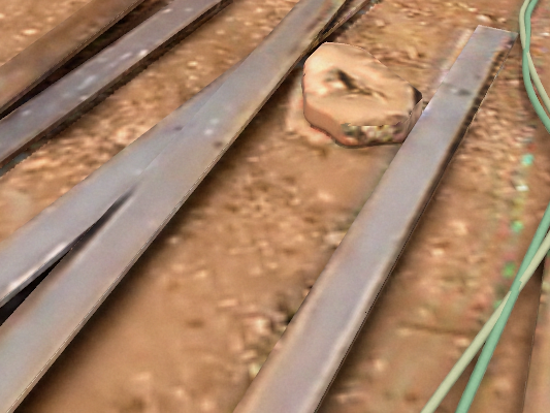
### Work out how far the green cord at (532,259) is from the camera's viewpoint. (Unit: m)
0.223 meters.

### What's the distance to the tan stone at (348,86) from the camera position? (Unit: m)
0.296 meters.

### The point at (236,262) — depth? (Unit: m)
0.244 meters.

### How do the point at (116,125) and the point at (172,330) compare, which is closer to the camera?
The point at (172,330).

### What's the range from the camera to the long metal strip at (114,63)? (Unit: m)
0.319 meters.

### What is the true 3D distance from the green cord at (532,259) to the long metal strip at (114,63)? (Unit: m)
0.190 meters.

### am i right that the point at (109,324) is further from camera than the point at (286,132)
No.

